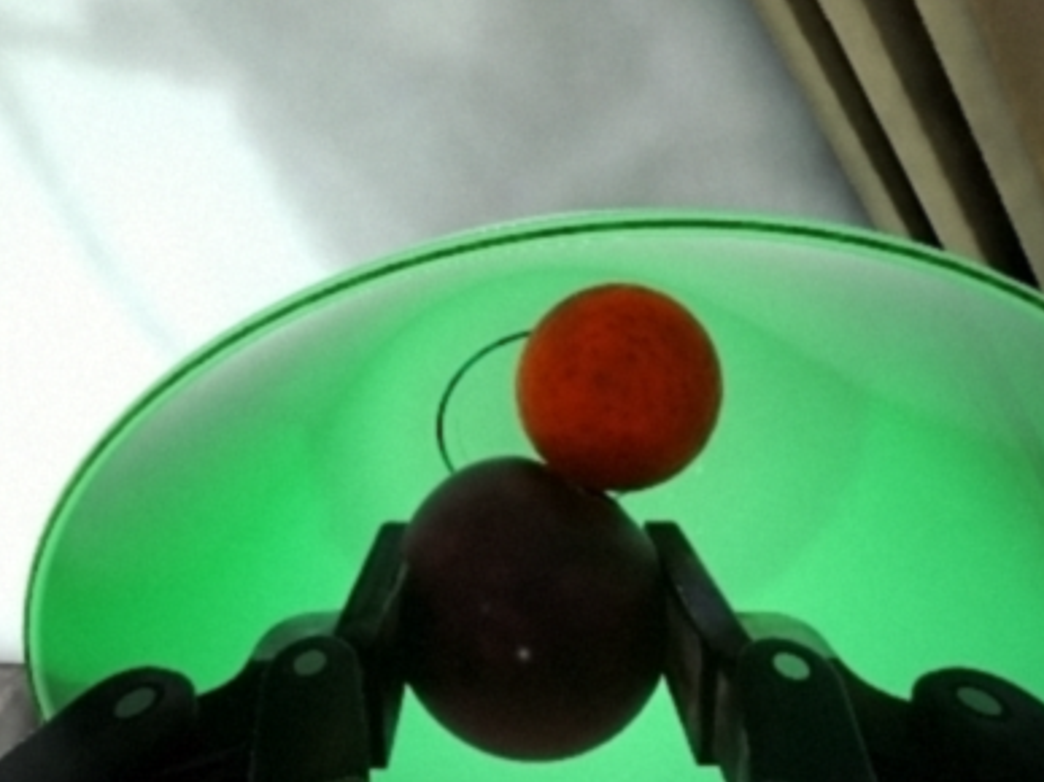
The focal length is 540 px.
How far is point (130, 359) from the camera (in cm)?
14.3
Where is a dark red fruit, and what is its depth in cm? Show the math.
Pixel: (492, 605)
Edges: (407, 614), (665, 602)
Span in pixels = √((665 - 407)² + (614 - 602)²) = 258 px
Actual span ≈ 4.3 cm
Depth = focal length × actual span / span in pixels = 540 × 4.3 / 258 = 9.0 cm
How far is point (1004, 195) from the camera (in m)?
0.08
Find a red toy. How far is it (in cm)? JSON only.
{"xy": [602, 365], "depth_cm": 9.3}
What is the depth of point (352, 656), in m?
0.07
